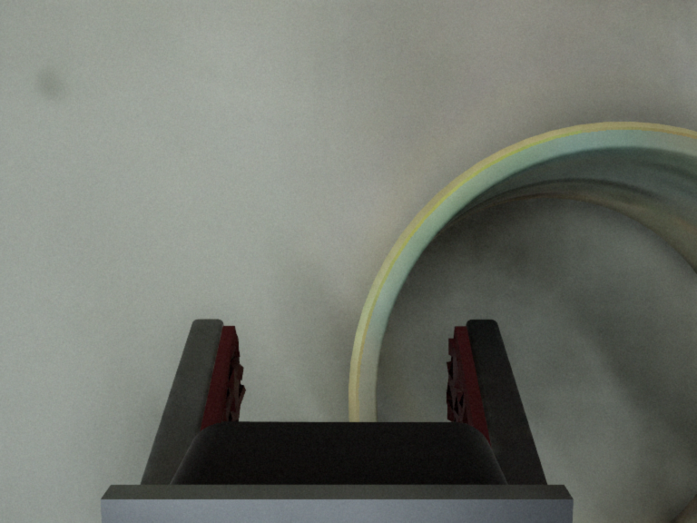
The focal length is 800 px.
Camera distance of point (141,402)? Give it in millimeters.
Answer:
Somewhere near 186 mm.
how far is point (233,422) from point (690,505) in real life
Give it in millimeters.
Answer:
153 mm
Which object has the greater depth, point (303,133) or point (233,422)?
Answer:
Point (303,133), by depth.
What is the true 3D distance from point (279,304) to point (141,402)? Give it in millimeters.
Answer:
About 39 mm.
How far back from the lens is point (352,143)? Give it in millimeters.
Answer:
190 mm from the camera.
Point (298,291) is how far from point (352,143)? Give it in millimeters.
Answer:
Straight line: 37 mm.
